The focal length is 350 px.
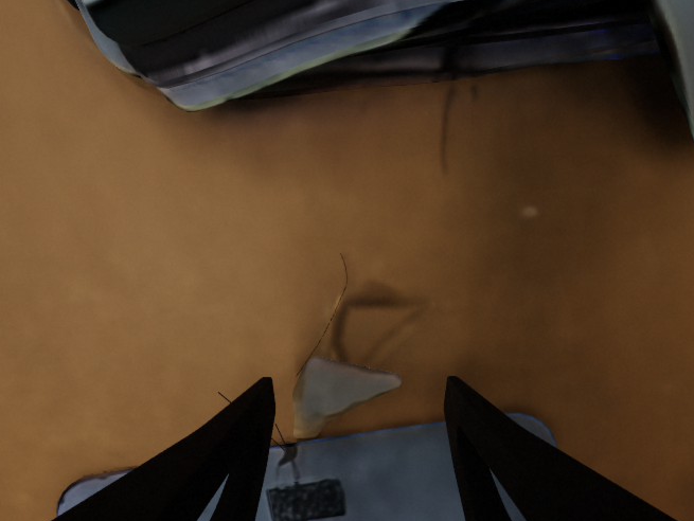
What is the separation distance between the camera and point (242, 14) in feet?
0.295

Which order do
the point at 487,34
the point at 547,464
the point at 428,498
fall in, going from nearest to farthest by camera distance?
the point at 547,464 < the point at 487,34 < the point at 428,498

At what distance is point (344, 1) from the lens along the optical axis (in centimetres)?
8.1

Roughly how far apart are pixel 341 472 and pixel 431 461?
0.115 feet

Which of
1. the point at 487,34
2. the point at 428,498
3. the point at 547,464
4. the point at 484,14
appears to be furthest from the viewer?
the point at 428,498

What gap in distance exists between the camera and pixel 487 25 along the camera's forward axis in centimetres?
9.7

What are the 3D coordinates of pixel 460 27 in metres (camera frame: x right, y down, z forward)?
(0.032, -0.064, 0.096)

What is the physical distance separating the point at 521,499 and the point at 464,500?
3.7cm

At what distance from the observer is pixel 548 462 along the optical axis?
6.1 cm

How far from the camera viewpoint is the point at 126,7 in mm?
99

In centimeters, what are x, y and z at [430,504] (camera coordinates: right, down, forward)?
(3.3, 9.6, 13.3)

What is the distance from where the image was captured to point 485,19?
96 mm

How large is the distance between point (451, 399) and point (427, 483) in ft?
0.179

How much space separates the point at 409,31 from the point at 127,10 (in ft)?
0.248

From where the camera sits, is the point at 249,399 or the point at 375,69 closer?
the point at 249,399

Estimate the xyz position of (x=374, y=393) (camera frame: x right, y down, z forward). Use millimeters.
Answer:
(11, 50, 129)

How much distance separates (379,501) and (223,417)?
8.9 cm

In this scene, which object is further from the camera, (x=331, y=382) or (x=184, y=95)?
(x=331, y=382)

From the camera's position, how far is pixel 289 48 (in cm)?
9.4

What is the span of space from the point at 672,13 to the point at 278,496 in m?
0.182

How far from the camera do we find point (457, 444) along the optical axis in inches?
3.78

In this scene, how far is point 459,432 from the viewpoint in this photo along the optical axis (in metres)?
0.097

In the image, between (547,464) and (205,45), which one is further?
(205,45)
